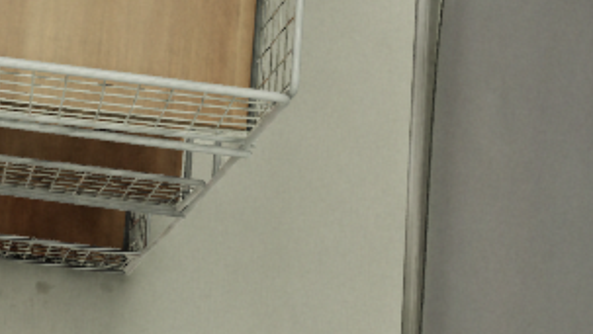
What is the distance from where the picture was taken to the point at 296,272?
3.338ft

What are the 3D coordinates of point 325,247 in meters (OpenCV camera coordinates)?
(0.021, 0.058, 1.027)

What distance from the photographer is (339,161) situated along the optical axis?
41.10 inches

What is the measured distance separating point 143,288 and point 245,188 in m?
0.105

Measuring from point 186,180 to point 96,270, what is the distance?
12.53 inches

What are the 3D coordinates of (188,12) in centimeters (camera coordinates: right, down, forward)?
(-4.6, -6.6, 59.7)

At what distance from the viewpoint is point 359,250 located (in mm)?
1033

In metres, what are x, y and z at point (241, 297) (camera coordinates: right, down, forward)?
(-0.039, 0.094, 1.003)

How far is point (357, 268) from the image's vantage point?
1.029 m

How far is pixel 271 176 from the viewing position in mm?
1028

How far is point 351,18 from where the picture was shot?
1.071 meters

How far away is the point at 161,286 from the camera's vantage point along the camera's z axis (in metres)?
0.991

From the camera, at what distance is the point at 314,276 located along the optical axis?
1020mm

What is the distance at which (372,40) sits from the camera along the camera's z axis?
3.515 ft
